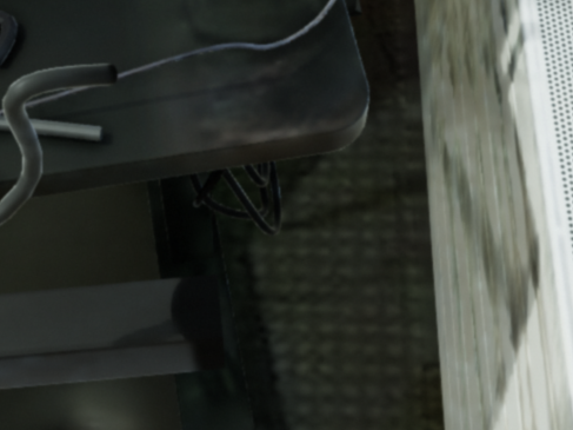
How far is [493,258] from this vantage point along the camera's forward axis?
951mm

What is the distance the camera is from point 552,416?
0.769 m

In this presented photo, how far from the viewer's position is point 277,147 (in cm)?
65.5

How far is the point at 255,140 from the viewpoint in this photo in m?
0.647

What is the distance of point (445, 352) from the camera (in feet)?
3.861

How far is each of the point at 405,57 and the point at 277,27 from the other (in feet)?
3.047

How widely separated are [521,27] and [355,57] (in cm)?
23.2

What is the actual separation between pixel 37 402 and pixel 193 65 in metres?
0.782

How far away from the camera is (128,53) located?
67.3 cm

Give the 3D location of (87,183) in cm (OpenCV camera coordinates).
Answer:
(-11.4, -1.8, 65.0)

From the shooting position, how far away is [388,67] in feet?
5.190

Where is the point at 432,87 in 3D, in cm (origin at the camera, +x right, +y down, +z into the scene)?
(16.1, -14.1, 127.7)

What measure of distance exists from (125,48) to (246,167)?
0.167 m

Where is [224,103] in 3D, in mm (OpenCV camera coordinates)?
(-36, -65, 658)

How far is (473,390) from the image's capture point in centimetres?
103.0

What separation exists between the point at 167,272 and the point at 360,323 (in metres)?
0.253

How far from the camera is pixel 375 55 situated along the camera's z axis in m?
1.591
